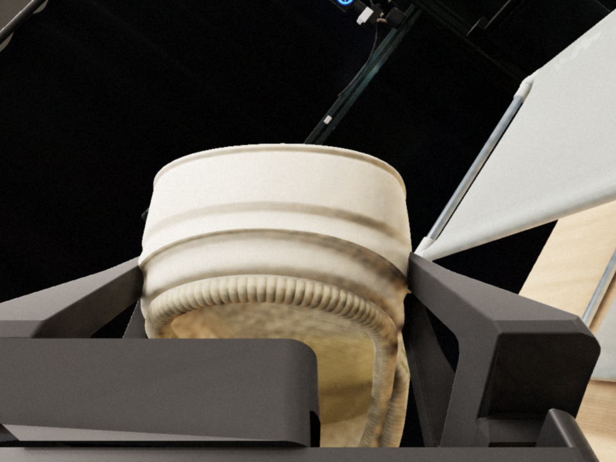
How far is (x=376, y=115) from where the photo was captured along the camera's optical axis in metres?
1.72

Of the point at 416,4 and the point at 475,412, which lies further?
the point at 416,4

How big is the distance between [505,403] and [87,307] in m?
0.09

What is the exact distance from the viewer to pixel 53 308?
102 millimetres

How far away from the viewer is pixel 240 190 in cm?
13.0

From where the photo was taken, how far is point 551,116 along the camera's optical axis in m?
0.45

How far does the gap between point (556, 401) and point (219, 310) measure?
0.367ft

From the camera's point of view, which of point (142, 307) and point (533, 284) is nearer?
point (142, 307)

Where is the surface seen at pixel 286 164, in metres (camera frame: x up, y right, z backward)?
(0.018, -0.006, -0.134)

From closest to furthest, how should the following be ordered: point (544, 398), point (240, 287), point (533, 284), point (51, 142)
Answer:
point (544, 398), point (240, 287), point (533, 284), point (51, 142)

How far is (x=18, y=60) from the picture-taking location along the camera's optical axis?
5.037 feet

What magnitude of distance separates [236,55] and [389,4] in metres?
0.59

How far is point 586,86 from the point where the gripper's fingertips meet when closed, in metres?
0.37

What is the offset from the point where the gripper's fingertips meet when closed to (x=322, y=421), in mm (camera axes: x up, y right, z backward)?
(-118, 19, -169)

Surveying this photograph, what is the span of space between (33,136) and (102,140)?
0.19m

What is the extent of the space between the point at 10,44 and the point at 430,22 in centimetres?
129.8

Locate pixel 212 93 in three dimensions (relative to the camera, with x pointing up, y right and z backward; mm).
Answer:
(439, -304, -1597)

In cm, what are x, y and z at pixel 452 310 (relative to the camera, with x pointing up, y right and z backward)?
(-1.8, 3.3, -11.7)

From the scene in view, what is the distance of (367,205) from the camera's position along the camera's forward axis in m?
0.14

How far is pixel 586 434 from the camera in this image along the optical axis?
44.9cm

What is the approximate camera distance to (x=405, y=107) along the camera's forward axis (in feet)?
5.77

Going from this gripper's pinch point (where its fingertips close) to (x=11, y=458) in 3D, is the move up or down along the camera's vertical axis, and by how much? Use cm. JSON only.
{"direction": "down", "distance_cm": 2.0}

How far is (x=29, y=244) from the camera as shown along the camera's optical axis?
142.3 centimetres

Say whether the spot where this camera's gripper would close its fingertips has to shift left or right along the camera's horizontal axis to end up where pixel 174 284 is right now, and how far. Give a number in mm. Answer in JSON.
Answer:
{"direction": "left", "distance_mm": 26}

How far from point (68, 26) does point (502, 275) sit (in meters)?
1.63

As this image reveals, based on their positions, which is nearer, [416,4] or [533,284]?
[533,284]

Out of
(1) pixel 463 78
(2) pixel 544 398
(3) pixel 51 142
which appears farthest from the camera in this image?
(1) pixel 463 78
